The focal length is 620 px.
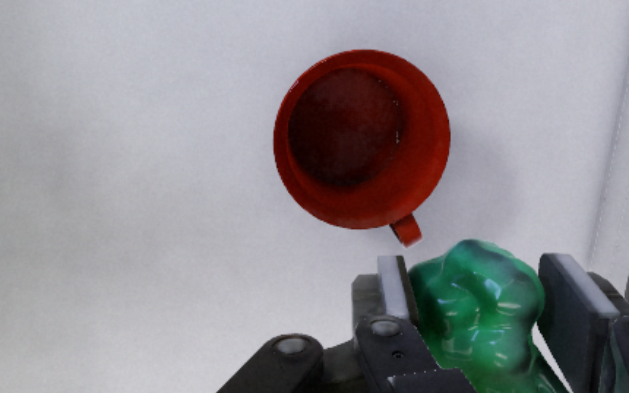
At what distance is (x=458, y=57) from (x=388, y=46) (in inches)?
1.73

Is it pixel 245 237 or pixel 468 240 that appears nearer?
pixel 468 240

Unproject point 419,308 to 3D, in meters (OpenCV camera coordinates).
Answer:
(0.026, 0.029, 0.154)

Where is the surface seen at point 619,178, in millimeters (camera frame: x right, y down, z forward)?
(192, -11, 385)

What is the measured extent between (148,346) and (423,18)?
271 mm

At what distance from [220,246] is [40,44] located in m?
0.155

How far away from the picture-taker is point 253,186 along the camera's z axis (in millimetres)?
387

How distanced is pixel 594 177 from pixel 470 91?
0.340 feet

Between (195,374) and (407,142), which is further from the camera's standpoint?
(195,374)

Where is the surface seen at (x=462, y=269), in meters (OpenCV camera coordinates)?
(0.036, 0.018, 0.149)

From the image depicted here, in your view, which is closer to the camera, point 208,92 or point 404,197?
point 404,197

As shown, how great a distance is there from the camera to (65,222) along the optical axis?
1.255 ft

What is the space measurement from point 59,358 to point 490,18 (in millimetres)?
347

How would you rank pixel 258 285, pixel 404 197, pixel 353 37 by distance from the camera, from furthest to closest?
pixel 258 285, pixel 353 37, pixel 404 197

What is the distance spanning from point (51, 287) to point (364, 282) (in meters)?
0.300

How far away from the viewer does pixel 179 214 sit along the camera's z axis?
15.23 inches

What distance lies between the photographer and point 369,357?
0.361 ft

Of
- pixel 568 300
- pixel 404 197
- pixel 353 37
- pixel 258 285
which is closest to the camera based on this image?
pixel 568 300

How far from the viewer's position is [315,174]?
1.259 feet

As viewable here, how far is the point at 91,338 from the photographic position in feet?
1.312

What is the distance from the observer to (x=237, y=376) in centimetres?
10.5

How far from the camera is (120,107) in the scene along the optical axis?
371 mm

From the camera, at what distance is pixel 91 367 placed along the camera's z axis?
40.4cm
